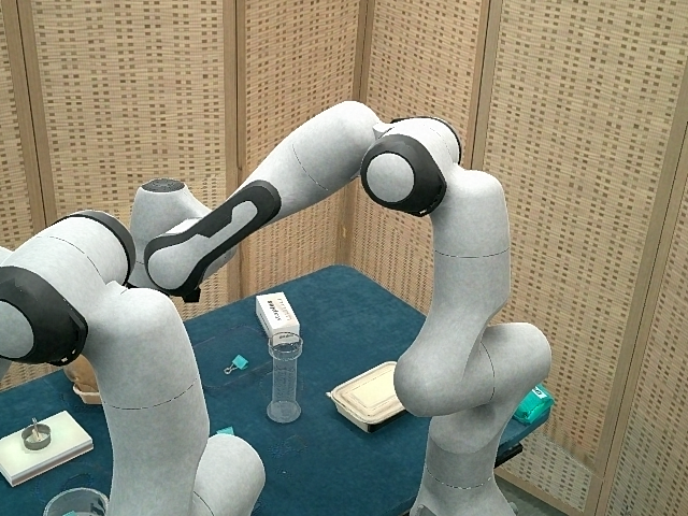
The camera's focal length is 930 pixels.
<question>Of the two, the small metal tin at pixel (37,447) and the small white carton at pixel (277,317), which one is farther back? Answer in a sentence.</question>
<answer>When the small metal tin at pixel (37,447) and the small white carton at pixel (277,317) are compared by camera distance, the farther is the small white carton.</answer>
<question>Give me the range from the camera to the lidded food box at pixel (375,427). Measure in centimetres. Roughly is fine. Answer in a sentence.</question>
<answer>The range from the camera to the lidded food box at pixel (375,427) is 177 cm.</answer>
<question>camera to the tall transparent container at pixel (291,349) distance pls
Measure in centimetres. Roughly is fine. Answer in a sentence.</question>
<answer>The z-distance from the camera to the tall transparent container at pixel (291,349) is 178 cm.</answer>
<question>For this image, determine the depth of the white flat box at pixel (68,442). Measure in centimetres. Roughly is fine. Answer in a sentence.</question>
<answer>Looking through the camera, the white flat box at pixel (68,442) is about 169 cm away.</answer>
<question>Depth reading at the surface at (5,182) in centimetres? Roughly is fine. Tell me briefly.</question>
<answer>The surface at (5,182) sits 216 cm from the camera.</answer>
